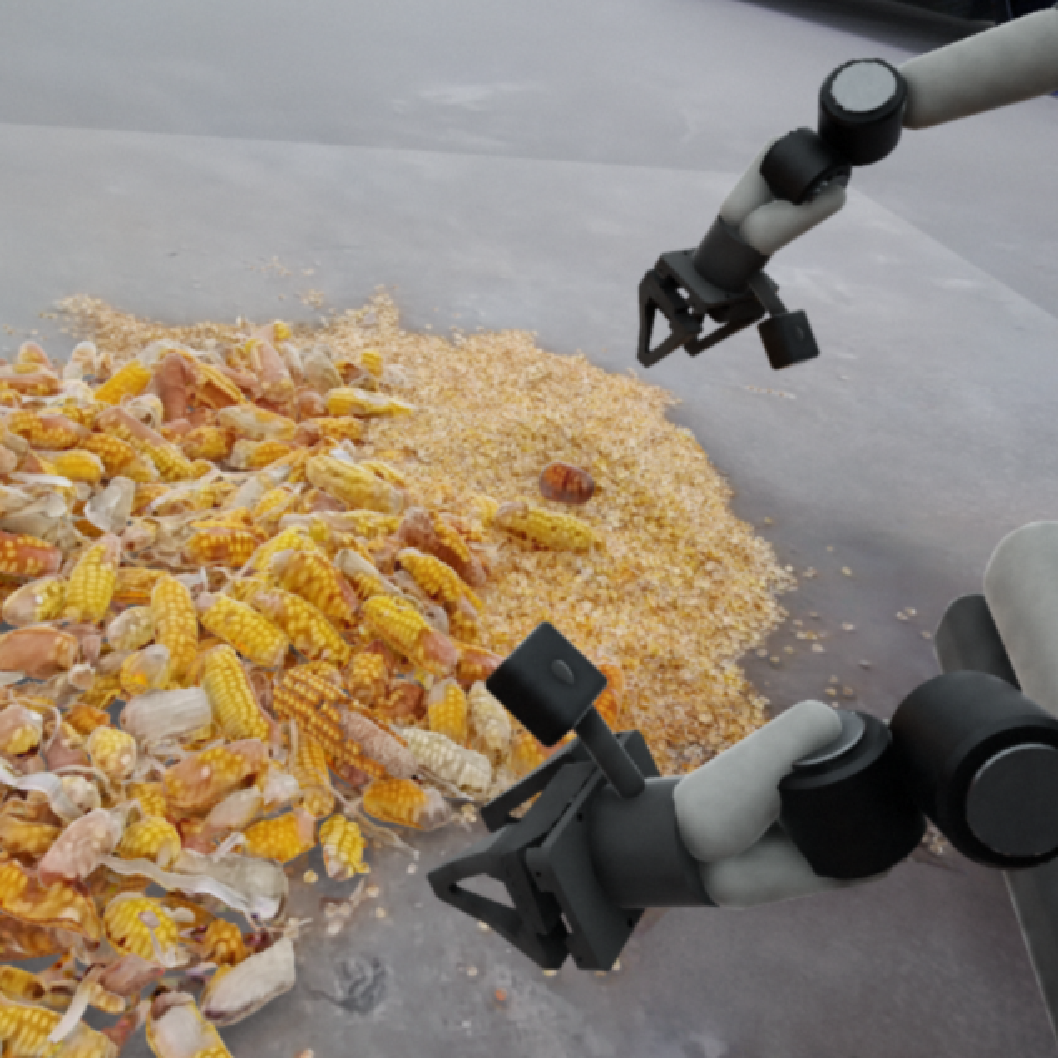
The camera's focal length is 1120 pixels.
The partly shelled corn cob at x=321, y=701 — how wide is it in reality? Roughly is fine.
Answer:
About 4 cm
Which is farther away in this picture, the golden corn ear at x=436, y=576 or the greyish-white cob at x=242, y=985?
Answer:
The golden corn ear
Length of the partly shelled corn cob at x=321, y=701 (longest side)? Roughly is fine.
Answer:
About 11 cm
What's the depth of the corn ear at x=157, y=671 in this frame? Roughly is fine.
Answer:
About 75 cm
